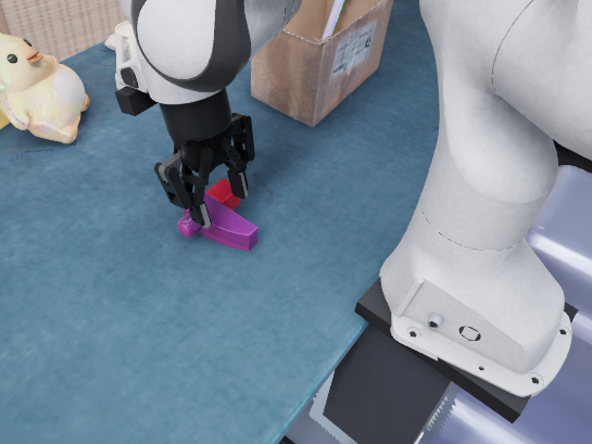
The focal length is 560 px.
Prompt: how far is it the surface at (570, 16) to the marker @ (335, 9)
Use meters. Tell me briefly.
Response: ~0.65 metres

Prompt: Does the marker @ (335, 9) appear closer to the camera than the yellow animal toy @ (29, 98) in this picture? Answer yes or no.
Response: no

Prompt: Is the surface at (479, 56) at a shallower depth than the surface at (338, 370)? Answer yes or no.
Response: yes

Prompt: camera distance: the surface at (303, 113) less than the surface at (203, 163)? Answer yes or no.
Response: no

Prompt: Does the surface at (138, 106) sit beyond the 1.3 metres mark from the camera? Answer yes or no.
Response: no

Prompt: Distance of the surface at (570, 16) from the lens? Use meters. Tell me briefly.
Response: Estimated at 0.36 metres.

